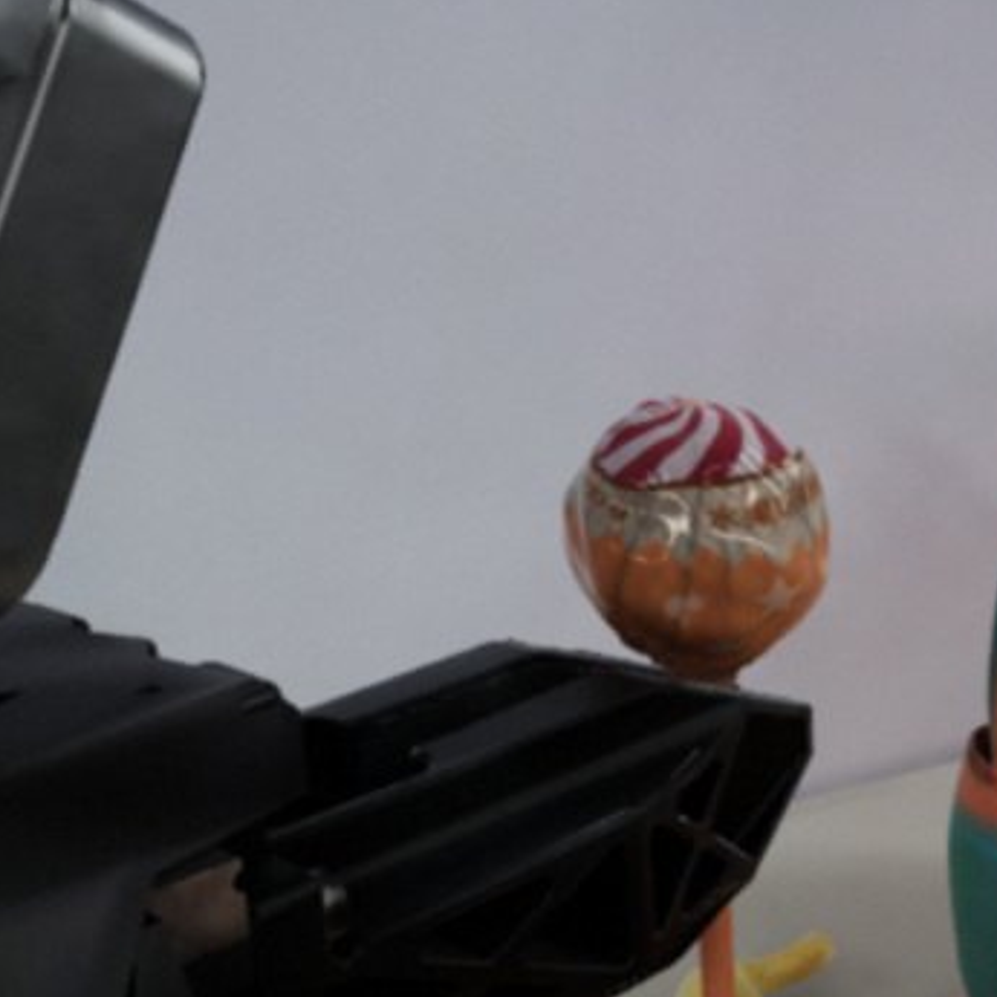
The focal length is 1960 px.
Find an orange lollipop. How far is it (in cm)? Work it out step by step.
Pixel: (744, 541)
Edge pixels: (602, 436), (794, 628)
Size in pixels = √((794 − 602)² + (628 − 436)²) = 272 px
True size ≈ 2.7 cm
Depth = focal length × true size / size in pixels = 1960 × 2.7 / 272 = 19.5 cm
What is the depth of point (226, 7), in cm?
66.2
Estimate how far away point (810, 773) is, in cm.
86.1
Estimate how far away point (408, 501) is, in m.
0.74
